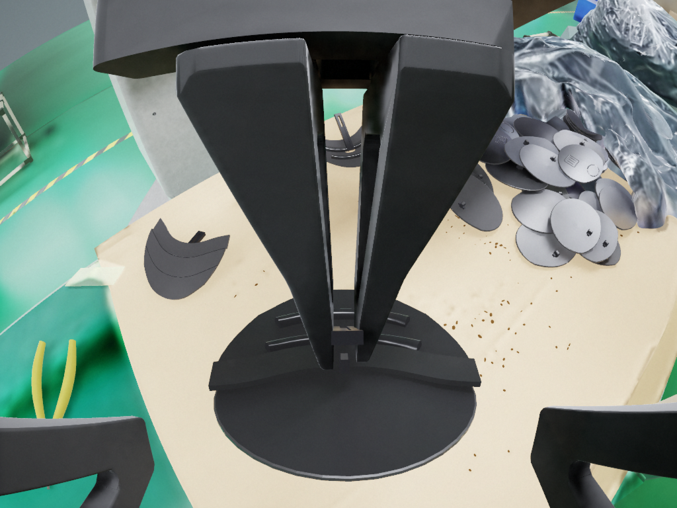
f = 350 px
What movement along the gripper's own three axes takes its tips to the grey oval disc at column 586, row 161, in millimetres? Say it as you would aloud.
two hundred seventy-eight millimetres to the right / one hundred thirty-six millimetres up / two hundred fifty-nine millimetres forward

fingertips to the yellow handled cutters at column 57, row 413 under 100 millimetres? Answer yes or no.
no

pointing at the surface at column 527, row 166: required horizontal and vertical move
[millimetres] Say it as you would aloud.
two hundred one millimetres to the right / one hundred twenty-five millimetres up

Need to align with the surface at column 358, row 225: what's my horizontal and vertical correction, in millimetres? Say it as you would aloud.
five millimetres to the right / forty-eight millimetres up

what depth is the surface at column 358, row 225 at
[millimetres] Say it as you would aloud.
one hundred three millimetres

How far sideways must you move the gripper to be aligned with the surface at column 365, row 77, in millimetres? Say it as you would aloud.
seven millimetres to the right

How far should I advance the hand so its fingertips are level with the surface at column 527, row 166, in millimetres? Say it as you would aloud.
two hundred seventy millimetres

